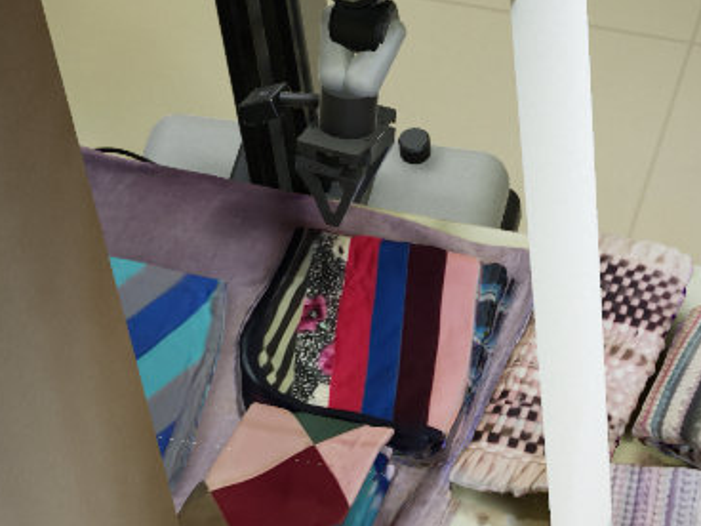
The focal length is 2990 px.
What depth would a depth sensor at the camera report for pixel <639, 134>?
Somewhere near 4.01 m.
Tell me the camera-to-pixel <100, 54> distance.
About 4.19 m from the camera.
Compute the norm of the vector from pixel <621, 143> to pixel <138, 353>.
That's roughly 1.23 m.
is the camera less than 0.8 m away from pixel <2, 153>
Nope.
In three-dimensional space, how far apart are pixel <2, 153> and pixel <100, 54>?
2.66 m or so.
